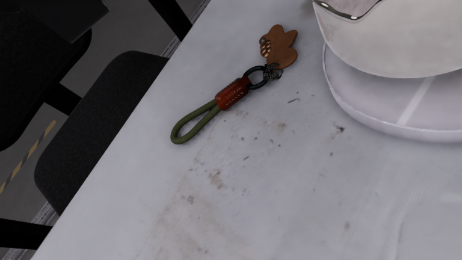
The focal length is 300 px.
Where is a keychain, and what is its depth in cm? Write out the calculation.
Pixel: (278, 49)
Edges: (189, 140), (296, 30)
Size in the image = √((296 − 189)² + (140 − 30)²) = 153 px
Actual size ≈ 15.7 cm
Depth = focal length × actual size ÷ size in the image = 300 × 15.7 ÷ 153 = 30.8 cm
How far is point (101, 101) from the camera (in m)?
0.839
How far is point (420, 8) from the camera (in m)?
0.145
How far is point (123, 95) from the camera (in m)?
0.801
